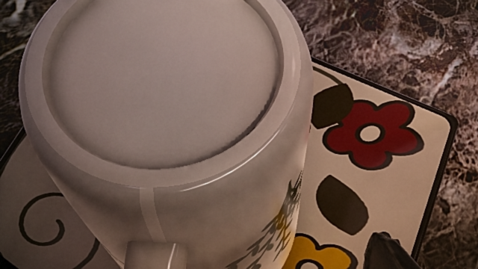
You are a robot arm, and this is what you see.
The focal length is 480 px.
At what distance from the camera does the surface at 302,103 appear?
112 millimetres.
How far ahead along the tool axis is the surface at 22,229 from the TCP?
80 millimetres.
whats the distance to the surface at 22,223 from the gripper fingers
150 millimetres.
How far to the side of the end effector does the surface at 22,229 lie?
Left by 93 millimetres.
